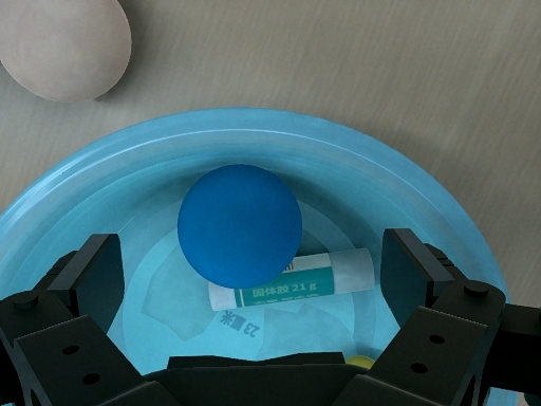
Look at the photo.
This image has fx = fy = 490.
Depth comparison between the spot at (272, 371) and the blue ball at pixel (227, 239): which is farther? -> the blue ball at pixel (227, 239)
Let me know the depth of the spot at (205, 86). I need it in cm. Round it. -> approximately 26 cm
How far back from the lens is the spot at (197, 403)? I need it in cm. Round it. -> approximately 7 cm
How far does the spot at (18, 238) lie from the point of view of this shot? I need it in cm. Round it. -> approximately 19 cm
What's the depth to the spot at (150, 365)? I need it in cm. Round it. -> approximately 29 cm
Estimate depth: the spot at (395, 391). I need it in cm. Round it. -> approximately 6 cm
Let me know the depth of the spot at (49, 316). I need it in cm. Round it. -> approximately 10 cm
